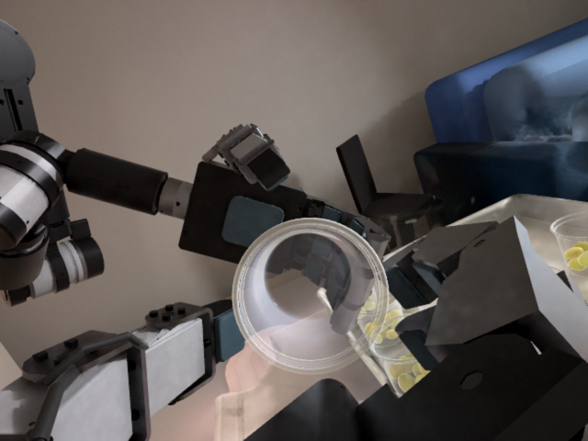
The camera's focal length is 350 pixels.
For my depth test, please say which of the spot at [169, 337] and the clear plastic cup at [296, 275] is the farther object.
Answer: the clear plastic cup at [296, 275]
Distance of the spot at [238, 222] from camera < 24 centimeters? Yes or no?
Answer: no
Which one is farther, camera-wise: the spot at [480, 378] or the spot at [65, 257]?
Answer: the spot at [65, 257]
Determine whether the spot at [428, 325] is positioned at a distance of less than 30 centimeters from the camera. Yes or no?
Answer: yes
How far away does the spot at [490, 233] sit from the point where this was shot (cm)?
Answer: 10.3 centimeters
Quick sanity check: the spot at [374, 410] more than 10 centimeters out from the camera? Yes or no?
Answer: no
